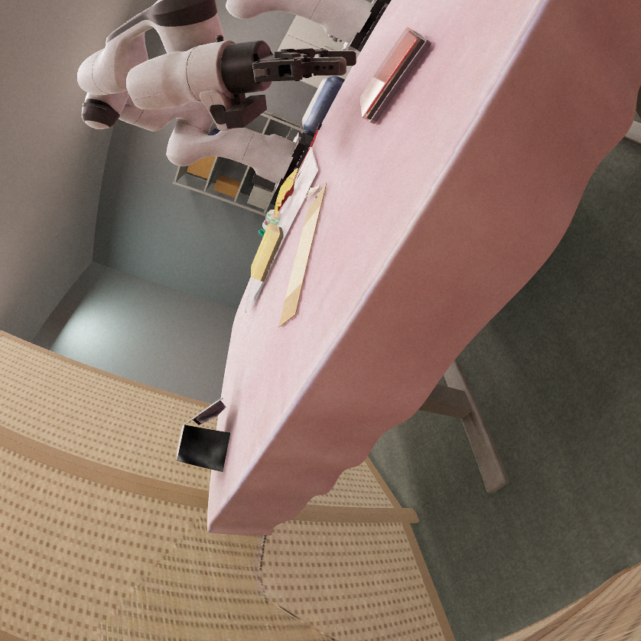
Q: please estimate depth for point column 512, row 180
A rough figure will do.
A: 21 centimetres
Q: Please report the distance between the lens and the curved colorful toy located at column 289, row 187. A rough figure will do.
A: 71 centimetres
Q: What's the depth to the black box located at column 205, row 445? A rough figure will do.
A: 56 centimetres
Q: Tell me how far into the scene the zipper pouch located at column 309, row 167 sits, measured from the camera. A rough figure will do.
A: 67 centimetres
